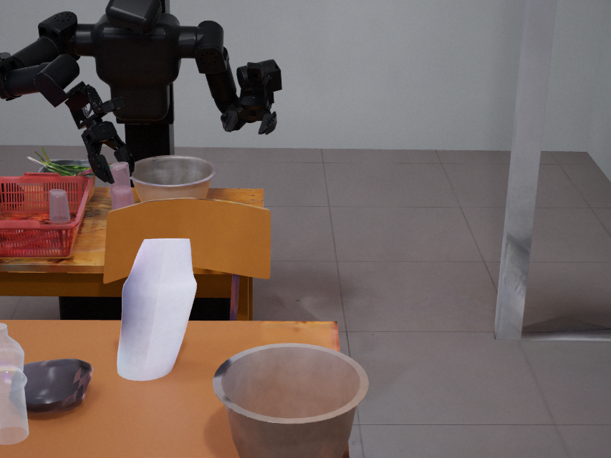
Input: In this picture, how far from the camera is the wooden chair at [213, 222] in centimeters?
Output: About 286 centimetres.
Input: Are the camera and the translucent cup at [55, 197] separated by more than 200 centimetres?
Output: yes
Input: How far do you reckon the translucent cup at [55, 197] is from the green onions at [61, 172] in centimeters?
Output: That's roughly 19 centimetres.
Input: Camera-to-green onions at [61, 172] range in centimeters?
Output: About 337 centimetres from the camera.
